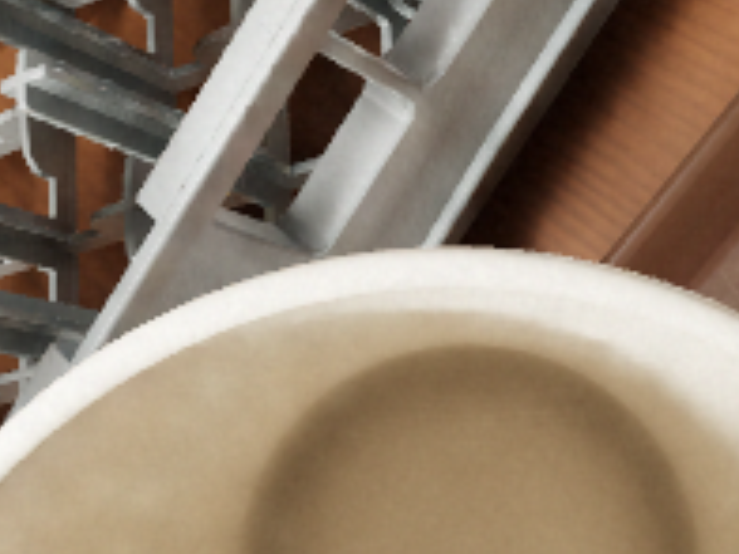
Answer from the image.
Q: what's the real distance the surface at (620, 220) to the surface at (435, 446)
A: I'd say 145 mm.
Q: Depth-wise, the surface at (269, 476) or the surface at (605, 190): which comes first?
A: The surface at (269, 476), it seems.
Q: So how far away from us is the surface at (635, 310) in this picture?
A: That's 74 mm.
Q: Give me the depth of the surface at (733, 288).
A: 267 mm, roughly.
